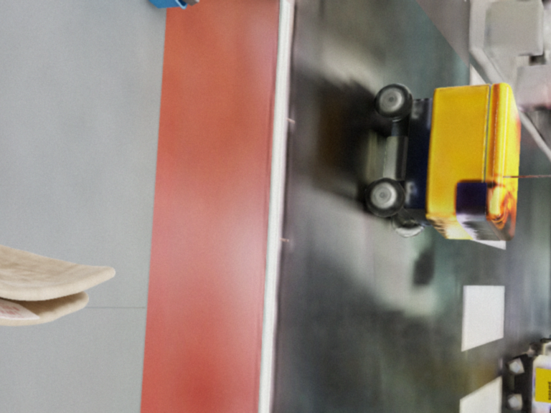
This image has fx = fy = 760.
Operator: From the camera, how far is the surface at 92,211 (meters)? Round it. Just the number.
Robot: 2.1
Operator: Between the surface at 73,314 and the surface at 103,59, how far is it (meters)? Round it. Just the number.
Robot: 0.7
Operator: The surface at 95,201 is how far from the camera (meters)? Round it. Just the number.
Robot: 2.1
Operator: Find the depth of the surface at 66,400. (Unit: meters) Round it. Just the number.
Robot: 2.0
